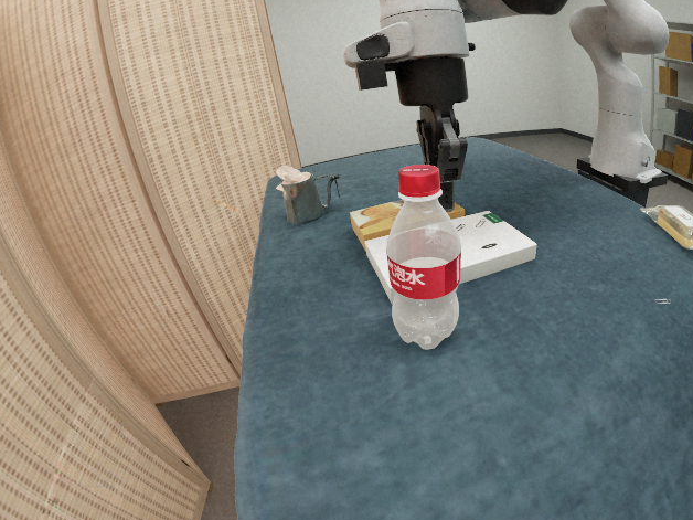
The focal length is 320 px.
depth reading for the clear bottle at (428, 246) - 8.3 inches
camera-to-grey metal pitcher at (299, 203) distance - 21.2 inches
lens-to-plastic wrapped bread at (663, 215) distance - 12.9 inches
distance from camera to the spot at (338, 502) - 6.6 inches
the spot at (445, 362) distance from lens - 10.0 inches
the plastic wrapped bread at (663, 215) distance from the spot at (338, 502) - 23.6 inches
